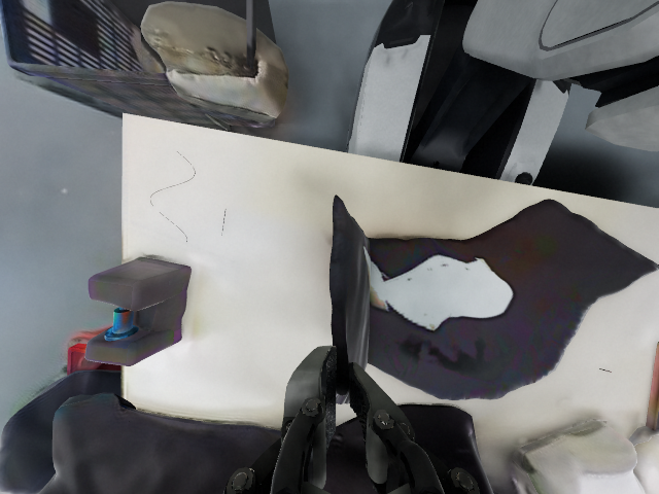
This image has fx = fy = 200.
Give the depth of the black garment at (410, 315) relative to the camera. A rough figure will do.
30 cm

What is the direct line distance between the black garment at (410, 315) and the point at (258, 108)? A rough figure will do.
65 cm

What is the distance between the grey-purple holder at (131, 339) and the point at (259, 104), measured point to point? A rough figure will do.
61 cm

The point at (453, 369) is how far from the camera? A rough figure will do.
32 cm

